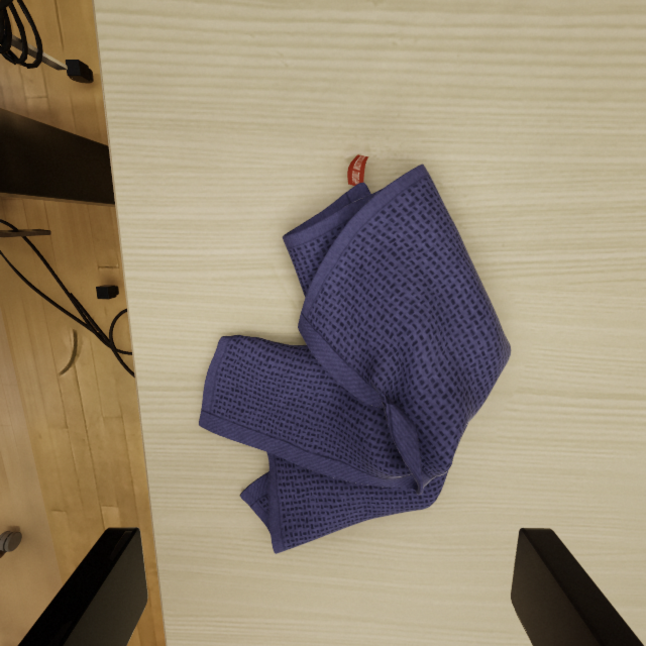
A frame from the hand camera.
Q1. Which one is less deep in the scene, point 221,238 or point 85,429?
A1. point 221,238

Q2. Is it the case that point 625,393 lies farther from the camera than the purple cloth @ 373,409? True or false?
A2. true

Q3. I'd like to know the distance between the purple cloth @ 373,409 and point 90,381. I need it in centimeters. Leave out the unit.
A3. 110.6

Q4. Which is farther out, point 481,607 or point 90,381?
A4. point 90,381

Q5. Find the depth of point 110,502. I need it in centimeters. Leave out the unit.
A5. 117.7

